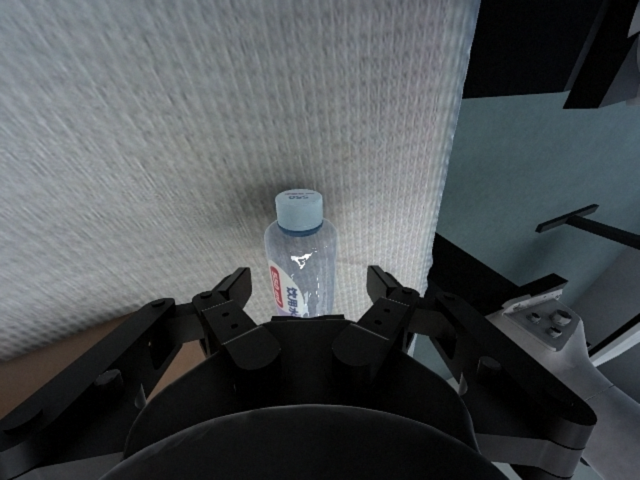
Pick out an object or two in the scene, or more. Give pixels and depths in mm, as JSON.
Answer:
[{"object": "clear plastic bottle", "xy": [289, 253], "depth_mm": 128}]

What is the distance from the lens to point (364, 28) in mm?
119

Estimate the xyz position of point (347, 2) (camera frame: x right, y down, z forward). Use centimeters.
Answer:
(1.6, -13.5, 11.1)

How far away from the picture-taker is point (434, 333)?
9.5cm

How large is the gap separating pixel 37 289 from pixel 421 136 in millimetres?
325

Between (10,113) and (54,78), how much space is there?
3.0 centimetres

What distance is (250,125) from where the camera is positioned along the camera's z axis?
0.424 feet

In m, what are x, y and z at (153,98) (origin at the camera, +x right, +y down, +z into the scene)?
(-0.094, -0.080, 0.110)

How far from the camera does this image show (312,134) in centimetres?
14.2

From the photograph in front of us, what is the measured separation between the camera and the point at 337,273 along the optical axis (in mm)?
227

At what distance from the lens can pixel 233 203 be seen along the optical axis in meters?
0.153

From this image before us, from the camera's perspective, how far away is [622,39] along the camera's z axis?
15.4 cm

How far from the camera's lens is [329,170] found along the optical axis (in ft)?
0.523

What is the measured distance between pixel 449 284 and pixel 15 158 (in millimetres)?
599

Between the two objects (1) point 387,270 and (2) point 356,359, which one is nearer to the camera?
(2) point 356,359

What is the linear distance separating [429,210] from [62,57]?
0.910 feet

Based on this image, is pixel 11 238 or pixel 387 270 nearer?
pixel 11 238

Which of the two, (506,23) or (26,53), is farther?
(506,23)
